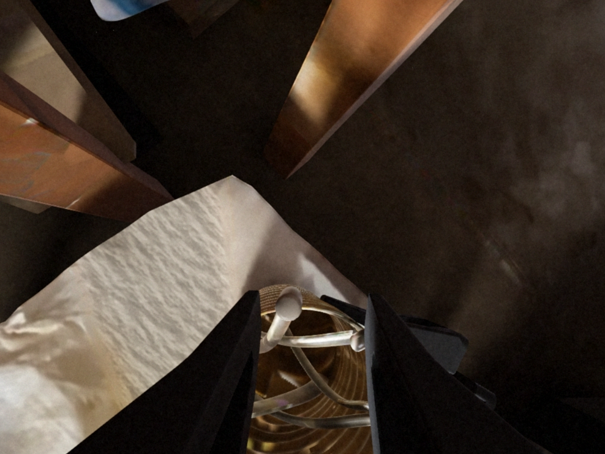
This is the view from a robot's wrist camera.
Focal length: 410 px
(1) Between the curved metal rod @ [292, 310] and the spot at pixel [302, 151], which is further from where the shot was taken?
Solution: spot at pixel [302, 151]
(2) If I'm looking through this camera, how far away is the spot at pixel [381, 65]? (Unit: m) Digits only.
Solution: 0.246
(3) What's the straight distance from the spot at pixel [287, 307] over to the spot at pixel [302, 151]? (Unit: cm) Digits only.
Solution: 36.6
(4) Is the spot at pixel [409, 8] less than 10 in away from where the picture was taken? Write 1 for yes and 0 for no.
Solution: 1
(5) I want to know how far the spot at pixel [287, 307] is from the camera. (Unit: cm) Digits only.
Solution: 11.5
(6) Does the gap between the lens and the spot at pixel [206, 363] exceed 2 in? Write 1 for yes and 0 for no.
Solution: 1
